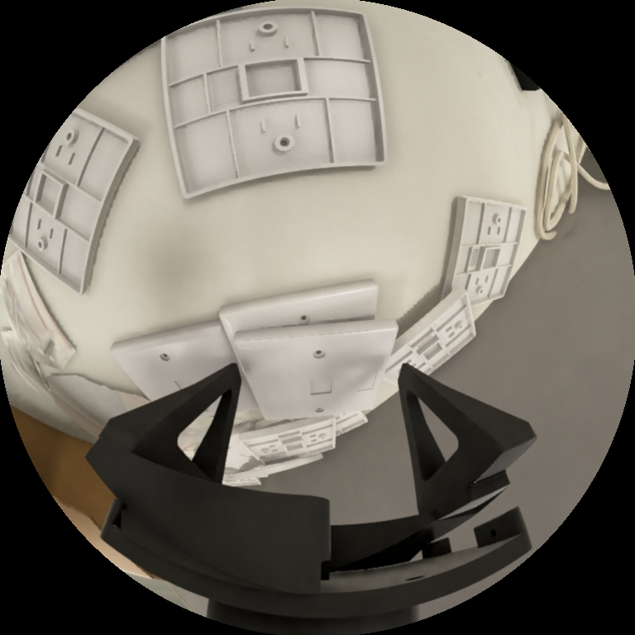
the depth at the spot at (362, 296), in inches? Reply in plain English. Seen from the camera, the spot at (362, 296) lies at a depth of 4.7 inches.
How far away does the white faceplate at (341, 369) sit from the point where this was shot, in inches? Reply in plain English. The estimated depth of the white faceplate at (341, 369) from the camera is 5.0 inches.
does the camera sit more than 10 inches from the spot at (296, 355)
Return a boolean. false
Compare the spot at (113, 175) with the spot at (502, 237): which one is closer to the camera? Reply in plain English. When the spot at (113, 175) and the spot at (502, 237) are compared by distance to the camera, the closer is the spot at (113, 175).
Where along the depth axis is the cream cord at (551, 236), counting from the camera, in inches? Reply in plain English. The z-distance from the camera to the cream cord at (551, 236) is 5.0 inches.
